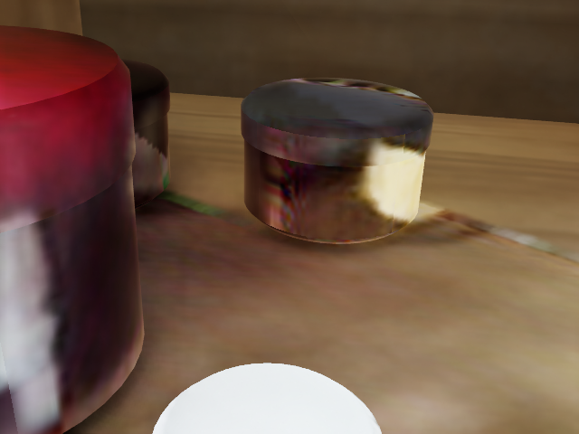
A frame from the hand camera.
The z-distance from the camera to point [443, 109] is 326 millimeters.
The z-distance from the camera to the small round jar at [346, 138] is 182 millimeters.
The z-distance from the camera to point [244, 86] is 336 millimeters.
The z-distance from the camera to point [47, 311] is 112 millimeters.
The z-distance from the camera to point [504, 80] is 316 millimeters.
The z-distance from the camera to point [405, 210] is 203 millimeters.
